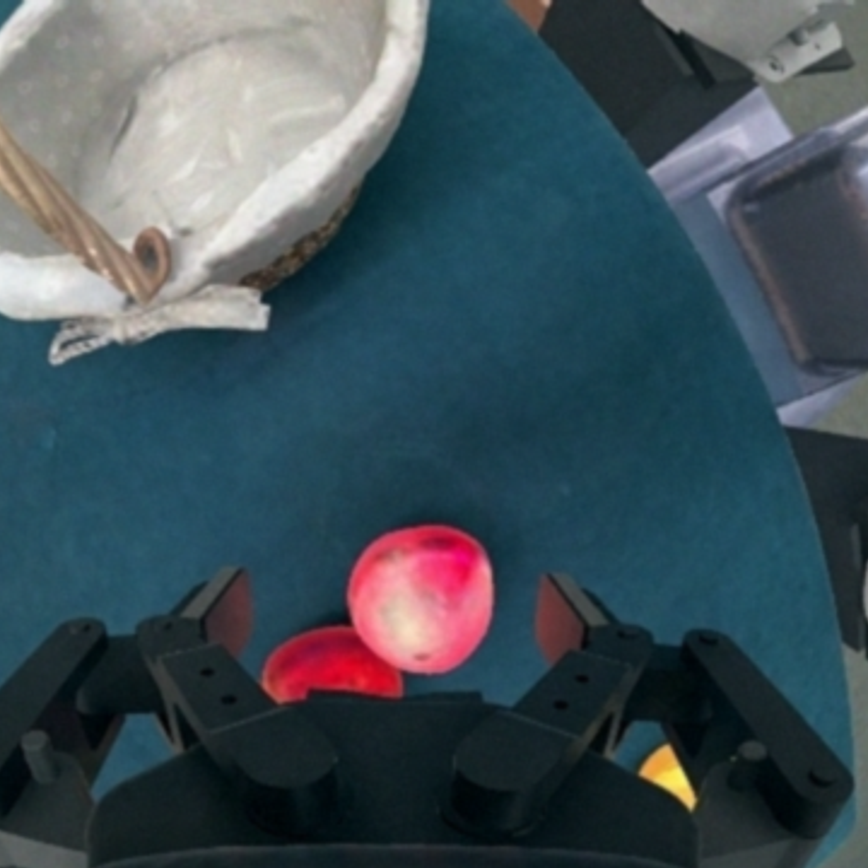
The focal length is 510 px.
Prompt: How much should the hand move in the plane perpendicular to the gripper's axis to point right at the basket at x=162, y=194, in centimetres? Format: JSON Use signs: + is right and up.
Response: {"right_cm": -13.4, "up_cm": 17.6}

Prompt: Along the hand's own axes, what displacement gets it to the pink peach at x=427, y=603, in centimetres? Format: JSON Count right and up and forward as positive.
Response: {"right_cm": 1.4, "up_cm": -3.3, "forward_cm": 6.4}

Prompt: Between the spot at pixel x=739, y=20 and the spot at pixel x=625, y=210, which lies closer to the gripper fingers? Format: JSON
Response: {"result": "spot at pixel x=625, y=210"}

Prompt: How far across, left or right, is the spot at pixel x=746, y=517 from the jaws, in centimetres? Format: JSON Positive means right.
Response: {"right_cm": 23.3}

